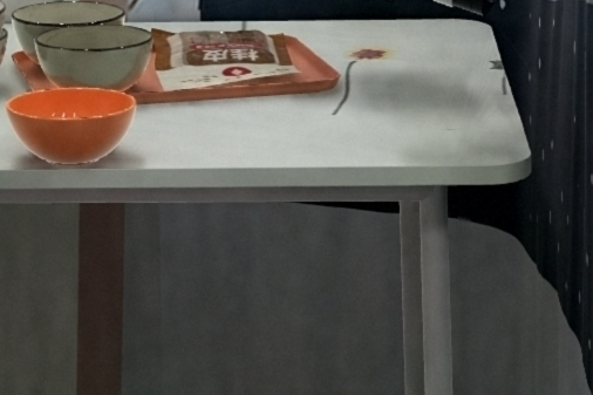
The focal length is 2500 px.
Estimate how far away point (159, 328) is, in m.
2.86
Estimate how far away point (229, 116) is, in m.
2.35
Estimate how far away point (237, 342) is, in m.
2.86
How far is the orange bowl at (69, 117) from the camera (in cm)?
214.3
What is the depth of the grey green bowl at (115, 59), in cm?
241.2
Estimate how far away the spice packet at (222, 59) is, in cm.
251.8
